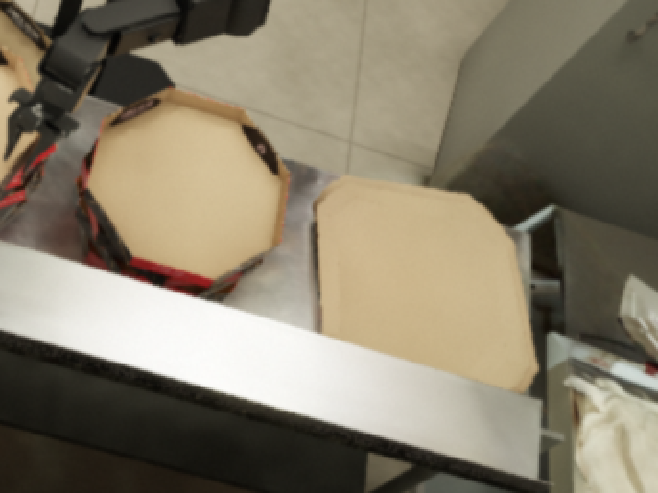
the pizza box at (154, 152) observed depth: 1.95 m
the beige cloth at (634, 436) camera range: 2.53 m
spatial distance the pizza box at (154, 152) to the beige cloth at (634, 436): 1.29 m
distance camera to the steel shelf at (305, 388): 1.83 m
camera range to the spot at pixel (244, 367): 1.80 m
